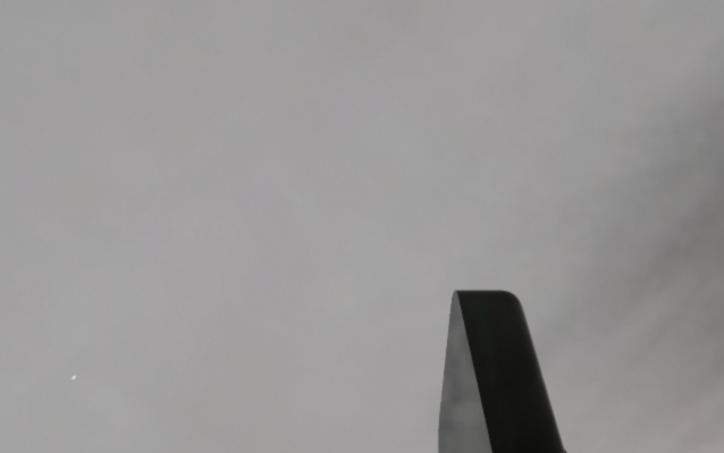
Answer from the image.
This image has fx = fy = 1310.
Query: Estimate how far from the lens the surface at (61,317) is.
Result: ~230 millimeters
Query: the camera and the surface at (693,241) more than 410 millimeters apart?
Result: no
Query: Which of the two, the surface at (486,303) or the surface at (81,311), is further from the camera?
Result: the surface at (81,311)
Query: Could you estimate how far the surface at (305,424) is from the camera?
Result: ~268 millimeters
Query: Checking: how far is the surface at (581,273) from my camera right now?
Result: ~268 millimeters
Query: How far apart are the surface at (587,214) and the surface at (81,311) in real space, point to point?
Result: ~99 millimeters
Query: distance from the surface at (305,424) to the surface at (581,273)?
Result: ~64 millimeters
